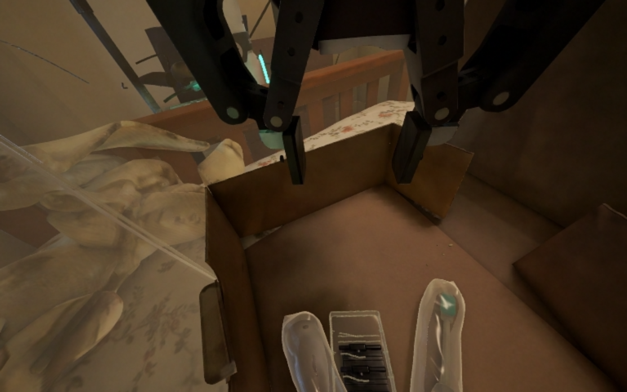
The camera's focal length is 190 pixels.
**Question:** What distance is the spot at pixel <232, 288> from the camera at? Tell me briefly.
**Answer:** About 167 mm from the camera.

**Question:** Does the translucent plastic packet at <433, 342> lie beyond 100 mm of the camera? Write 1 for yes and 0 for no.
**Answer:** 1

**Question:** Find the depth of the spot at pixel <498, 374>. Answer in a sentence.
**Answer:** The camera is 150 mm from the spot at pixel <498, 374>.

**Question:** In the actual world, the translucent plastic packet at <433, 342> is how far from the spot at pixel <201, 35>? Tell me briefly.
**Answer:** Around 226 mm, point to point.

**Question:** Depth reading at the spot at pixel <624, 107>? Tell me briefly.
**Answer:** Roughly 177 mm.

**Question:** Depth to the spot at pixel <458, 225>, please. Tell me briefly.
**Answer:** Close to 245 mm.

